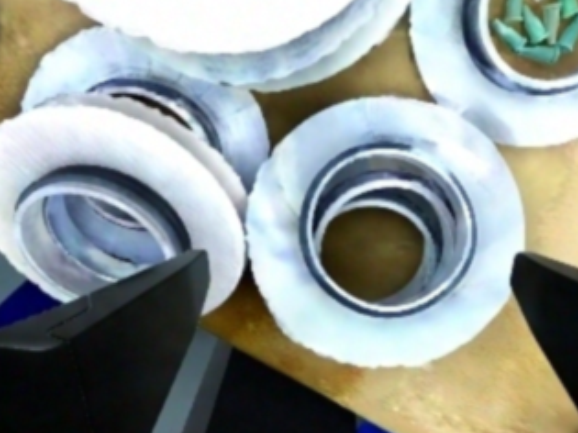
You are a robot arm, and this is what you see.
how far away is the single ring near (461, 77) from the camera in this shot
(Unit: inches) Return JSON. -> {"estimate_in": 6.2}
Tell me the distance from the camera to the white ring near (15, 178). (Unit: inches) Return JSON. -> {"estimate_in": 6.3}
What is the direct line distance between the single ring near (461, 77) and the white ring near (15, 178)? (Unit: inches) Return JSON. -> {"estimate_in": 7.2}
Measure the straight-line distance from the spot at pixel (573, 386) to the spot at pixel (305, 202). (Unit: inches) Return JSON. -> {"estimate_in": 3.8}
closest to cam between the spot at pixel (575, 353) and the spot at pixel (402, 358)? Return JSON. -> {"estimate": "spot at pixel (575, 353)"}
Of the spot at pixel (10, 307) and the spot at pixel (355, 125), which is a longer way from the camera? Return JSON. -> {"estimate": "spot at pixel (10, 307)"}
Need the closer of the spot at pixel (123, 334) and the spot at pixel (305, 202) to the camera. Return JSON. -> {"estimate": "spot at pixel (123, 334)"}
